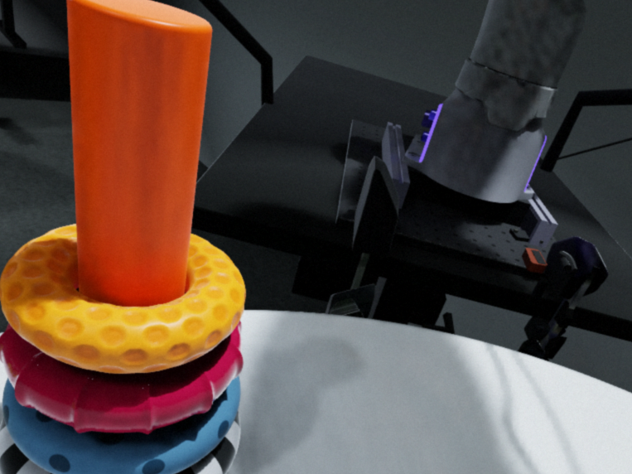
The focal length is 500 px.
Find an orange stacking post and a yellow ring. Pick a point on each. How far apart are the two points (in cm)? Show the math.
Orange stacking post: at (148, 79), depth ≈ 14.2 cm
Yellow ring: at (81, 322), depth ≈ 16.4 cm
Difference in the image plane ≈ 7.6 cm
Depth difference = 16.4 - 14.2 = 2.2 cm
Distance = √(difference in the image plane² + depth difference²) = √(7.6² + 2.2²) = 7.9 cm
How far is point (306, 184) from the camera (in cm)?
65.5
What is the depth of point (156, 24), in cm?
13.5
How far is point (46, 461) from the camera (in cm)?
19.0
